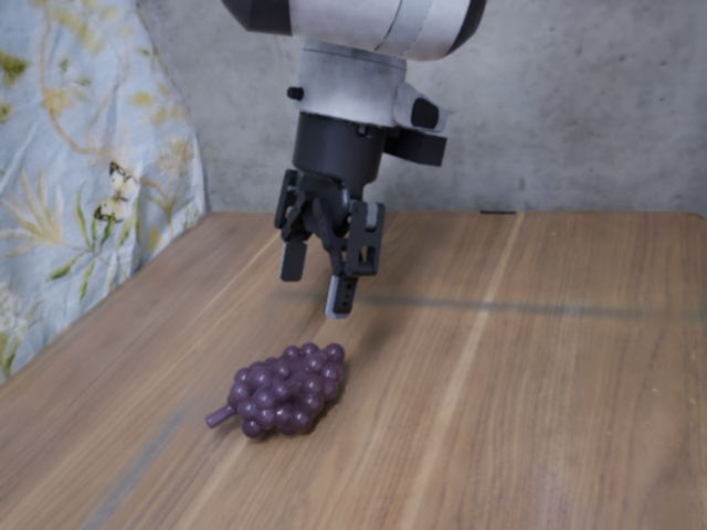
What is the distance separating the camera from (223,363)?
0.692 meters

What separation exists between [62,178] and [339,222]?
0.476m

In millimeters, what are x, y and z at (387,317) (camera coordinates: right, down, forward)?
(38, 59, 708)

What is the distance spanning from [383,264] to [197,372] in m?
0.269

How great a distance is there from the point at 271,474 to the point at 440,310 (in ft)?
0.862

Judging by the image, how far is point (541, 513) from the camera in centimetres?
45.8

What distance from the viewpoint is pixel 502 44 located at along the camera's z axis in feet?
2.516

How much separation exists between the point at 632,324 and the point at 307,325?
0.342 metres

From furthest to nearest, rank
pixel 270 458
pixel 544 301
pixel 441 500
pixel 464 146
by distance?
pixel 464 146 > pixel 544 301 > pixel 270 458 > pixel 441 500

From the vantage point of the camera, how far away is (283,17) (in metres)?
0.387

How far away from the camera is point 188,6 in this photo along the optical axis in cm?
91.4

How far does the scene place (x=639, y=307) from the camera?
639 mm

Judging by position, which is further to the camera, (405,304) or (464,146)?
(464,146)

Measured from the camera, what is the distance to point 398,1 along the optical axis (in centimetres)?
38.8

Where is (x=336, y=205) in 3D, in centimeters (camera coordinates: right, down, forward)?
(-1.4, -4.8, 52.0)

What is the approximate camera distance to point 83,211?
0.845 m

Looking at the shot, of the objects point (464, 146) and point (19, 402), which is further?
point (464, 146)
